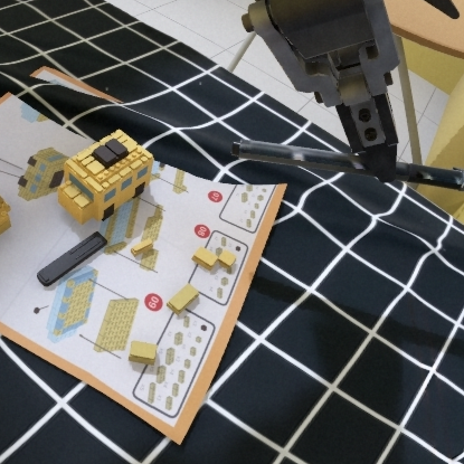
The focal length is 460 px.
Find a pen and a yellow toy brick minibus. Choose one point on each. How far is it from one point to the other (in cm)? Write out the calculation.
Pen: at (286, 157), depth ~ 21.1 cm
Yellow toy brick minibus: at (110, 176), depth ~ 22.0 cm
Difference in the image plane ~ 8.6 cm
Depth difference = 22.0 - 21.1 = 0.9 cm
Straight-line distance = sqrt(difference in the image plane**2 + depth difference**2) = sqrt(8.6**2 + 0.9**2) = 8.6 cm
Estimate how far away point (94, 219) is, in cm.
23.4
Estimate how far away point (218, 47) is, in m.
1.789
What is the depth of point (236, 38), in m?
1.875
